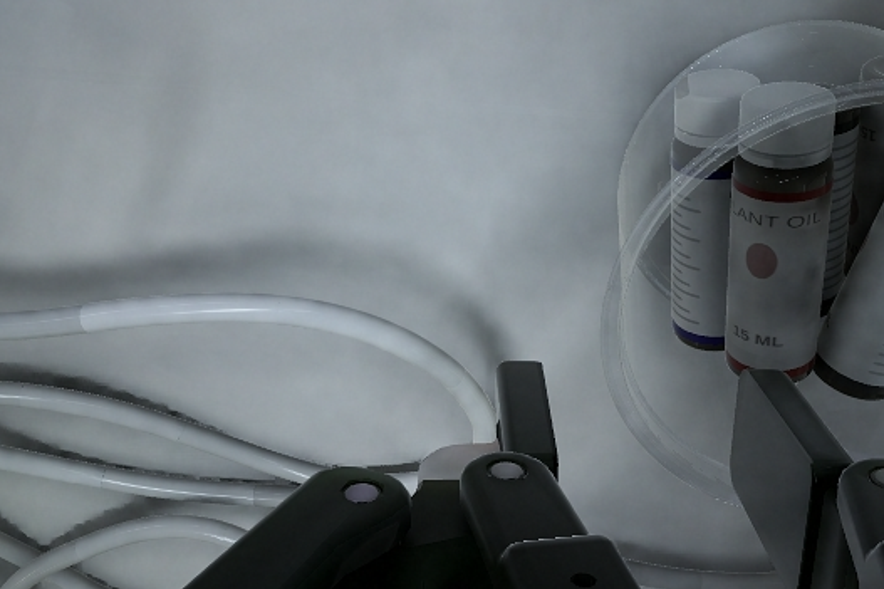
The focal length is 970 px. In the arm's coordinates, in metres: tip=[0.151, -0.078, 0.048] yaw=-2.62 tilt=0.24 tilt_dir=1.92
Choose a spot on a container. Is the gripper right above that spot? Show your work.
Container: at (740, 91)
Going straight down, the gripper lands at: (591, 129)
Offset right in the image ≈ 0.031 m
Offset up in the image ≈ 0.027 m
Image right, in the arm's axes = (cos(yaw), sin(yaw)) = (cos(-2.62), sin(-2.62)) = (-0.867, -0.498)
Image up, in the arm's axes = (-sin(yaw), cos(yaw)) = (0.498, -0.867)
Move = offset right × image right + offset up × image up = 0.031 × (-0.867, -0.498) + 0.027 × (0.498, -0.867) = (-0.013, -0.039) m
New position = tip + move = (0.151, -0.078) + (-0.013, -0.039) = (0.138, -0.117) m
Length of the move = √((-0.013)² + (-0.039)²) = 0.041 m
Lined up (within 0.02 m)? 0.041 ≥ 0.02, so no
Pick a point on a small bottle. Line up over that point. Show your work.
Small bottle: at (772, 317)
Going straight down, the gripper lands at: (591, 129)
Offset right in the image ≈ 0.046 m
Offset up in the image ≈ -0.031 m
Image right, in the arm's axes = (cos(yaw), sin(yaw)) = (cos(-2.62), sin(-2.62)) = (-0.867, -0.498)
Image up, in the arm's axes = (-sin(yaw), cos(yaw)) = (0.498, -0.867)
Move = offset right × image right + offset up × image up = 0.046 × (-0.867, -0.498) + (-0.031) × (0.498, -0.867) = (-0.055, 0.004) m
New position = tip + move = (0.151, -0.078) + (-0.055, 0.004) = (0.096, -0.074) m
Length of the move = √((-0.055)² + 0.004²) = 0.055 m
Lined up to begin with (within 0.02 m)? 0.055 ≥ 0.02, so no
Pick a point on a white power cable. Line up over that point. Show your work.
White power cable: at (135, 314)
Going straight down, the gripper lands at: (591, 129)
Offset right in the image ≈ -0.123 m
Offset up in the image ≈ -0.037 m
Image right, in the arm's axes = (cos(yaw), sin(yaw)) = (cos(-2.62), sin(-2.62)) = (-0.867, -0.498)
Image up, in the arm's axes = (-sin(yaw), cos(yaw)) = (0.498, -0.867)
Move = offset right × image right + offset up × image up = -0.123 × (-0.867, -0.498) + (-0.037) × (0.498, -0.867) = (0.088, 0.093) m
New position = tip + move = (0.151, -0.078) + (0.088, 0.093) = (0.239, 0.015) m
Length of the move = √(0.088² + 0.093²) = 0.128 m
Lined up to begin with (within 0.02 m)? 0.128 ≥ 0.02, so no
